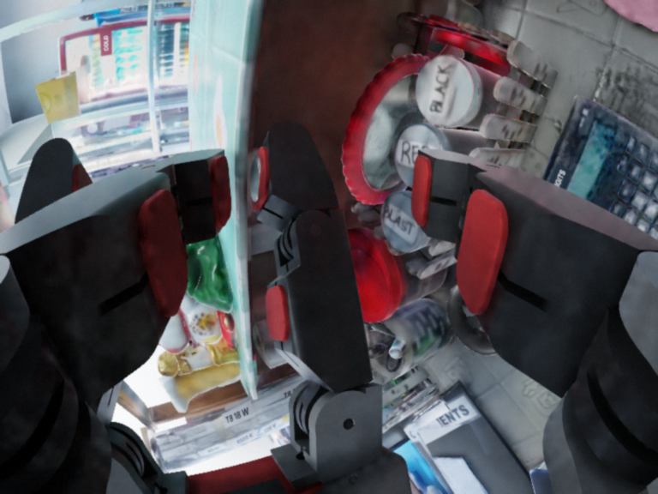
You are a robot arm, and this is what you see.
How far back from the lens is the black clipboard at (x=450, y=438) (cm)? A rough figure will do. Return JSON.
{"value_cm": 41}
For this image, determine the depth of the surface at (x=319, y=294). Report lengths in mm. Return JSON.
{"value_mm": 135}
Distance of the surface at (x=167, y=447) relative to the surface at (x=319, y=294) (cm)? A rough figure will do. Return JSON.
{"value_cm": 55}
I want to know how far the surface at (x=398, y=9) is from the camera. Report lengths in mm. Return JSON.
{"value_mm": 229}
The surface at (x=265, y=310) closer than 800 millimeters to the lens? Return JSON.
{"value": true}
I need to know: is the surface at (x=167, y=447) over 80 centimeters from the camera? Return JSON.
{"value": false}
